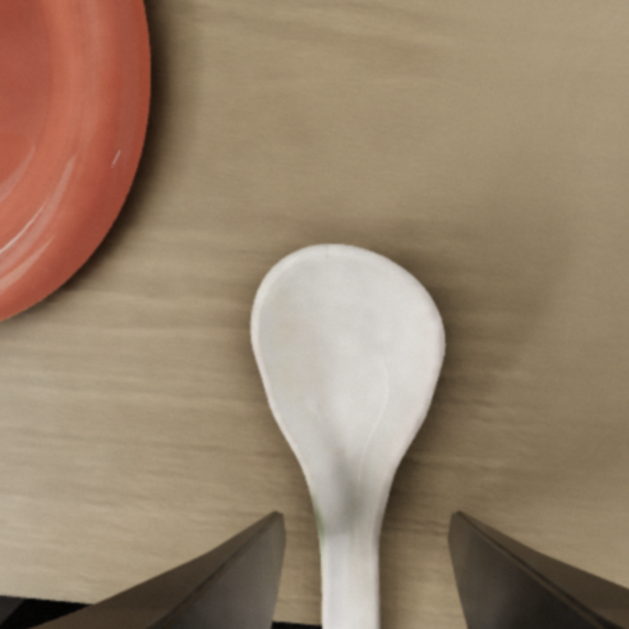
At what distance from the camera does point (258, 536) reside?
3.36 inches

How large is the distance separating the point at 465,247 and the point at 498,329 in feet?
0.078

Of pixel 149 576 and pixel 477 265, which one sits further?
pixel 149 576

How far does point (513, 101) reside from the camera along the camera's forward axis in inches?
3.97

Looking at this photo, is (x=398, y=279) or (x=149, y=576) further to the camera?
(x=149, y=576)

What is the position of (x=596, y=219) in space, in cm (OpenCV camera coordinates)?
(7.2, -2.4, 10.2)

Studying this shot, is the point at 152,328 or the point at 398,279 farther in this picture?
the point at 152,328

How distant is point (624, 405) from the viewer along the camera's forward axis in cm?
10.8

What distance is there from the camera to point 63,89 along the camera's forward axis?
0.105 metres

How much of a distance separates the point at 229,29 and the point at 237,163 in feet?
0.099

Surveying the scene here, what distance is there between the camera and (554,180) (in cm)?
10.2

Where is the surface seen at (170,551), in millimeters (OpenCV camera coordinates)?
(-42, 70, 128)

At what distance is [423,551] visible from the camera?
12.0 cm

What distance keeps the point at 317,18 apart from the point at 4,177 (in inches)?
3.34

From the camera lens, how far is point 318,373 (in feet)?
0.364

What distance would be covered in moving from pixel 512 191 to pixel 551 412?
0.060 meters

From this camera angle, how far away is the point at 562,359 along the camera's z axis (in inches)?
4.25
